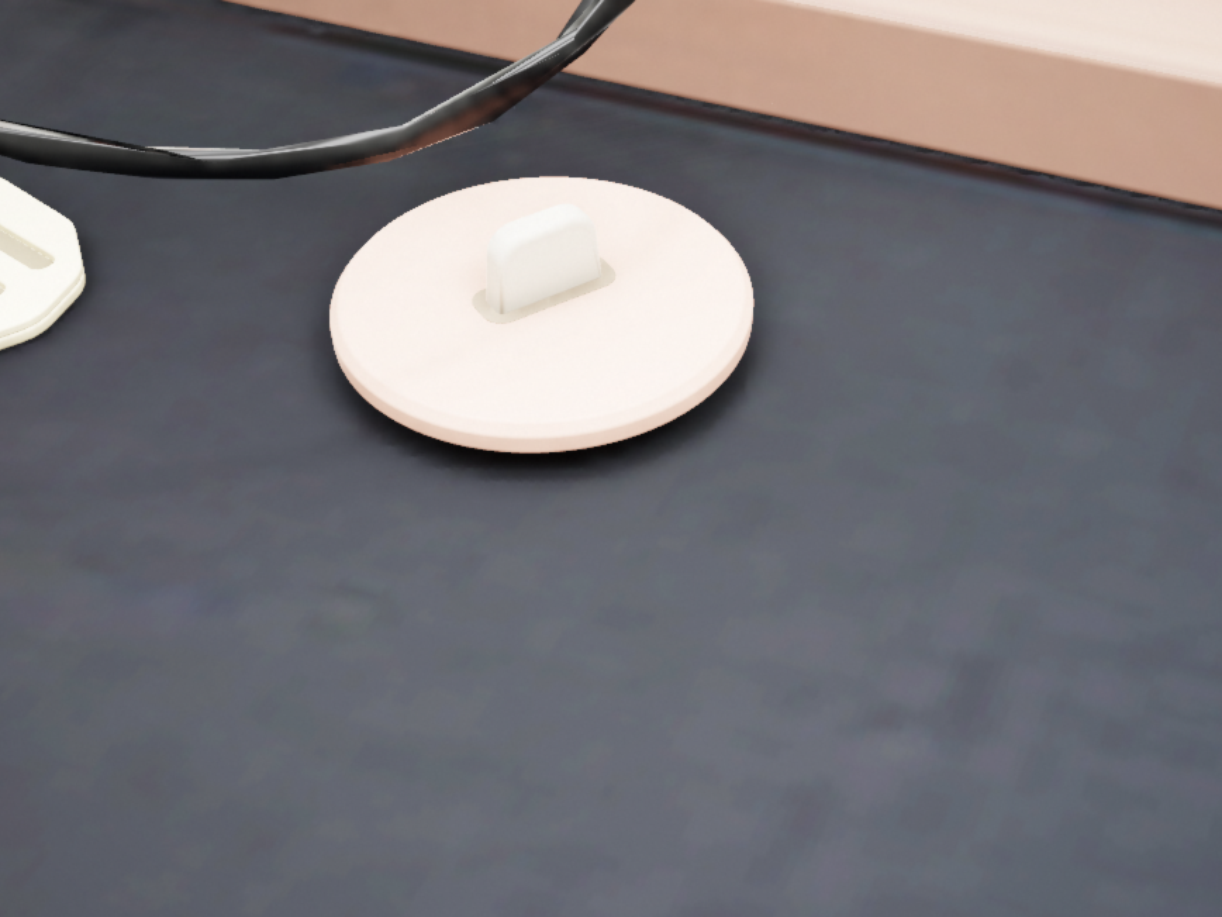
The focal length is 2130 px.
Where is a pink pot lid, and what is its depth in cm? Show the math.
Position in the image: (480, 300)
Endpoints: (329, 314), (752, 314)
Size in the image = 752 - 329 = 423 px
Physical size ≈ 9.7 cm
Distance = focal length · physical size / size in the image = 2130 · 9.7 / 423 = 48.8 cm
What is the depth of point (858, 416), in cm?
48.3
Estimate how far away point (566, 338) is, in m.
0.482
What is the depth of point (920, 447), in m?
0.474
